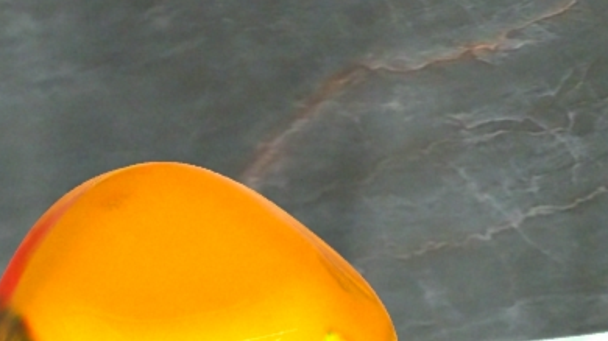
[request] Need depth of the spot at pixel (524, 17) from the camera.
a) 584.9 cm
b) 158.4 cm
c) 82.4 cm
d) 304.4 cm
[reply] c
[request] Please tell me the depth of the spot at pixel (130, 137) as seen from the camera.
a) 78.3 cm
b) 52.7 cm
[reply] a
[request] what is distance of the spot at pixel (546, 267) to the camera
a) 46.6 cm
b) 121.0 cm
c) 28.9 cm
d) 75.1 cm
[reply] d
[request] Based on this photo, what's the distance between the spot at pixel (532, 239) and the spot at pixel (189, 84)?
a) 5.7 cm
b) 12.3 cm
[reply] b
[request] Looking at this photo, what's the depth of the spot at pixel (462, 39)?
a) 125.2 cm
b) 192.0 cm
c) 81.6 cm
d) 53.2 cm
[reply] c
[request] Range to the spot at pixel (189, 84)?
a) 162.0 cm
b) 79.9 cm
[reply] b
